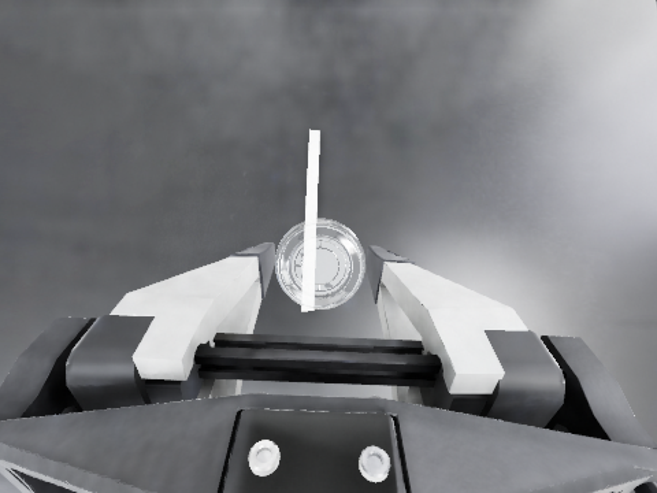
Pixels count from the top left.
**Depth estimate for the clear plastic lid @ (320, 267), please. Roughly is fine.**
17 centimetres

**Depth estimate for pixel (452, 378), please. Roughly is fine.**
7 centimetres

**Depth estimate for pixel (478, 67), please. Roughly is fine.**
29 centimetres

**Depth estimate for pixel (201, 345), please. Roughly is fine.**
9 centimetres

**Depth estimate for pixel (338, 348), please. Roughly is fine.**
9 centimetres

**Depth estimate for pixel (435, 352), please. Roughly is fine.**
8 centimetres

